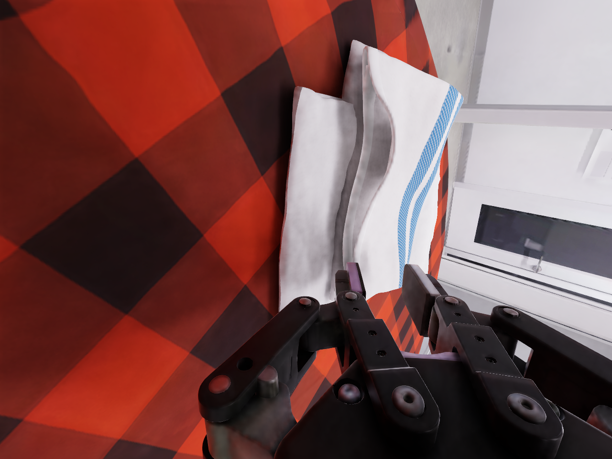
**Question:** i need the depth for pixel (x=204, y=246)
A: 67.8 cm
B: 22.1 cm
C: 38.7 cm
D: 12.6 cm
**Answer:** D

**Question:** What distance is pixel (x=395, y=413) from the camera at?
A: 6.4 cm
B: 11.5 cm
**Answer:** A

**Question:** At what distance from the camera does pixel (x=193, y=286) appear?
A: 12.7 cm
B: 23.8 cm
**Answer:** A

**Question:** How much distance separates the camera from pixel (x=87, y=60)?
A: 3.7 cm
B: 8.0 cm
C: 5.4 cm
D: 2.5 cm
**Answer:** B

**Question:** Check whether the distance from the camera to pixel (x=341, y=136) is below 9.2 cm.
A: No
B: Yes
**Answer:** A

**Question:** For the log: distance between pixel (x=395, y=413) and pixel (x=341, y=136)?
A: 13.0 cm
B: 19.4 cm
**Answer:** A

